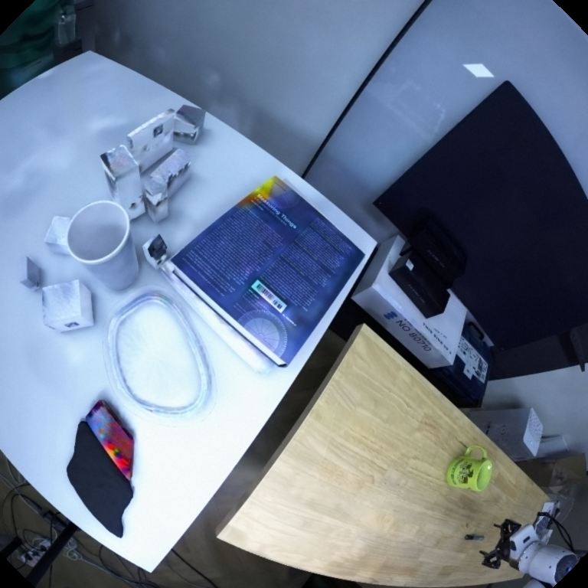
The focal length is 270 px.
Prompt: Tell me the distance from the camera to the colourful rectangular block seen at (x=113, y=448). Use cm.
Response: 26.8 centimetres

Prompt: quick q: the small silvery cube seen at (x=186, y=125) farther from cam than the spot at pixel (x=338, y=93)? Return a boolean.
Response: False

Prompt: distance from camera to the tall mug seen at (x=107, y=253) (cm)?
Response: 35.2 centimetres

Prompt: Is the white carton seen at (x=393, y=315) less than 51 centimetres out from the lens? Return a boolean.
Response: False

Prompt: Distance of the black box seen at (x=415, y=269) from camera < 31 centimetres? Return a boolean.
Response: False

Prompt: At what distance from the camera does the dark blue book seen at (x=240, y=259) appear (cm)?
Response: 37.1 centimetres

